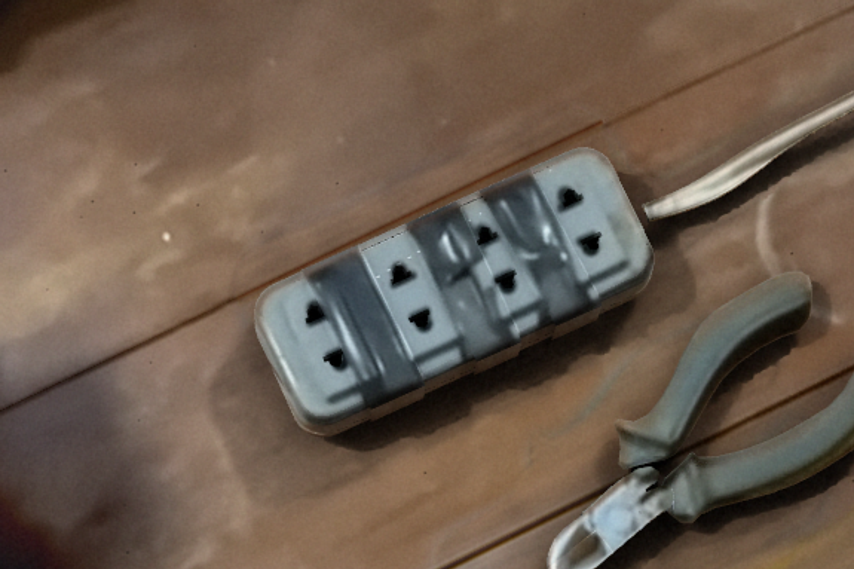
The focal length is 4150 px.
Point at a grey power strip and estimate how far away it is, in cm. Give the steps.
Pixel: (511, 251)
Endpoints: (274, 373), (634, 211)
Size in pixels = √((634 - 274)² + (373 - 211)²) = 395 px
True size ≈ 12.7 cm
Distance = focal length · true size / size in pixels = 4150 · 12.7 / 395 = 133.4 cm
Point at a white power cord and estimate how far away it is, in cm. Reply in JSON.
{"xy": [725, 179], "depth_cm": 136.0}
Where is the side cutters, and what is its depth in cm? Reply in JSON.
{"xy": [565, 556], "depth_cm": 133.2}
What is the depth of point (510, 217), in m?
1.33
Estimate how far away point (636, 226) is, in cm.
133.8
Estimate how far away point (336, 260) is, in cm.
133.0
